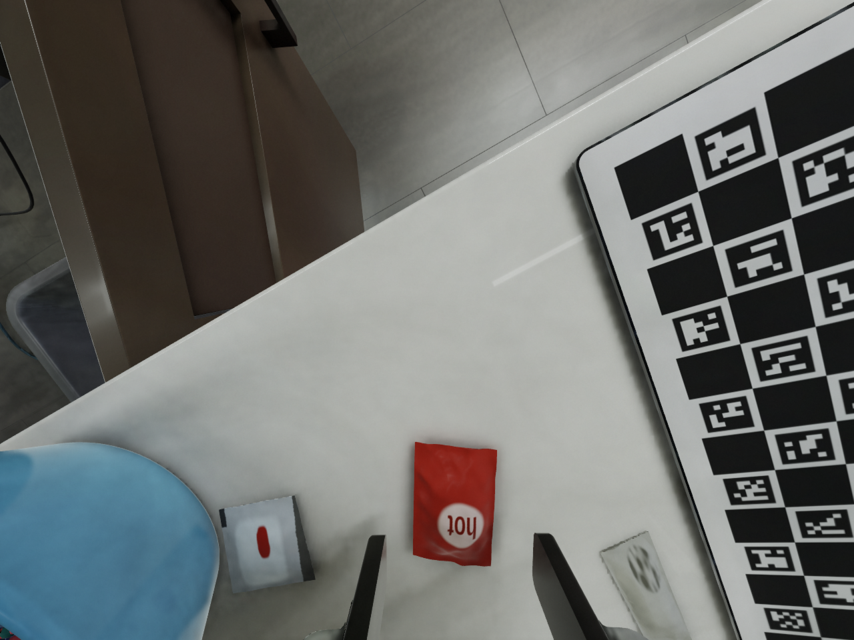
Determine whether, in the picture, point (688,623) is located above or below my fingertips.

Below.

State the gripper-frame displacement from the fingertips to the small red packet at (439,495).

Left 0.3 in, up 0.3 in, forward 0.6 in.

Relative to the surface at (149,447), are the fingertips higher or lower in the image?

Lower.

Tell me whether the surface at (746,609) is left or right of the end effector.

Right.

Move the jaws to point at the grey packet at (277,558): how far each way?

Left 3.4 in, down 1.3 in.

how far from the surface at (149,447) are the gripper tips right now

6.0 in.

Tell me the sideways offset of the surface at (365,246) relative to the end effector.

Left 1.5 in.

